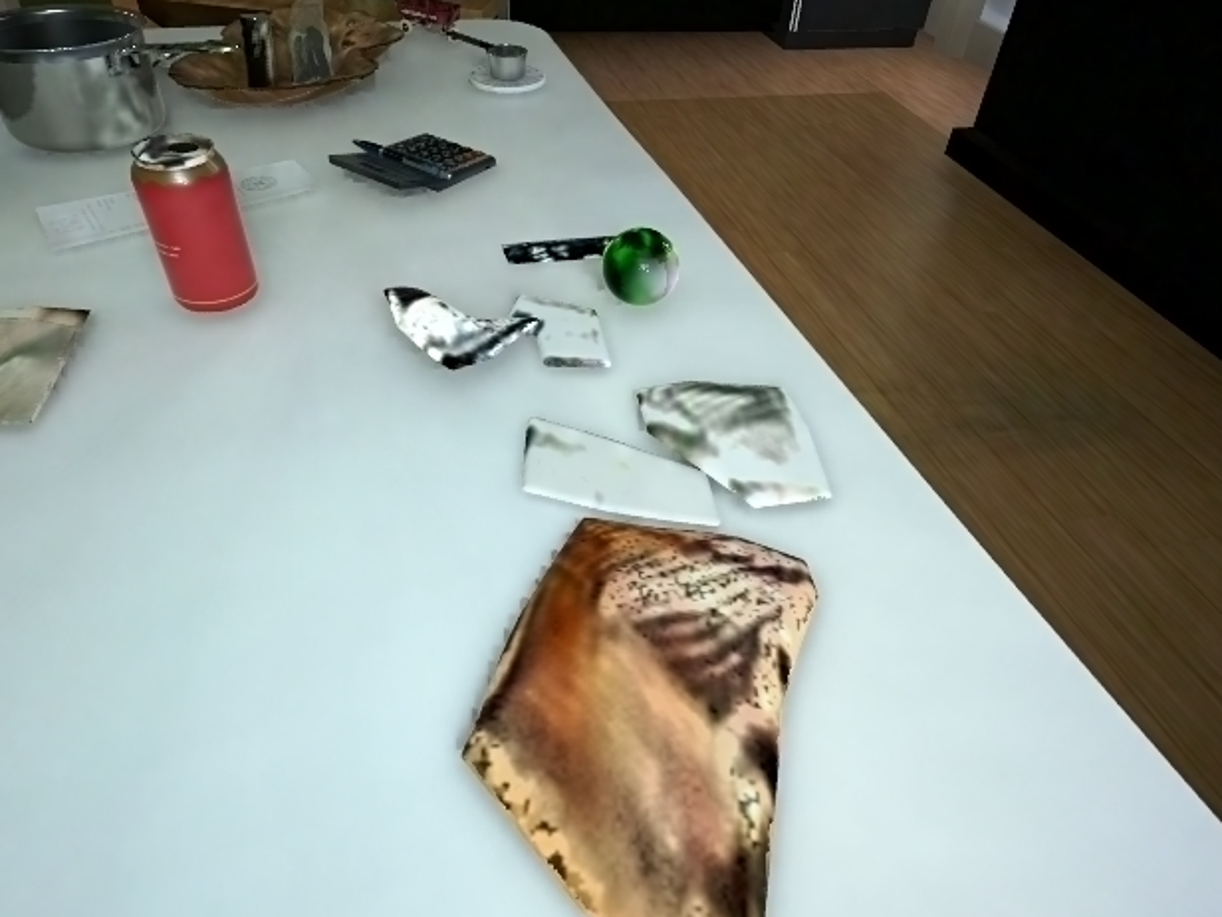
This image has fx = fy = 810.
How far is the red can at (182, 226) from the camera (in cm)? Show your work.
Physical size ≈ 6.7 cm
Endpoints: (151, 238), (239, 206)
Size in pixels = √((239 − 151)² + (238 − 206)²) = 94 px
Distance from the camera = focal length × physical size / size in pixels = 810 × 6.7 / 94 = 57.7 cm
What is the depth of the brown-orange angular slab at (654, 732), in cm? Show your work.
Physical size ≈ 14.1 cm
Endpoints: (482, 705), (779, 752)
Size in pixels = √((779 − 482)² + (752 − 705)²) = 301 px
Distance from the camera = focal length × physical size / size in pixels = 810 × 14.1 / 301 = 37.9 cm
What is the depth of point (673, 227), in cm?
79.3
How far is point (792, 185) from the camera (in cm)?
266.5
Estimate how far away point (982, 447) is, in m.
1.712
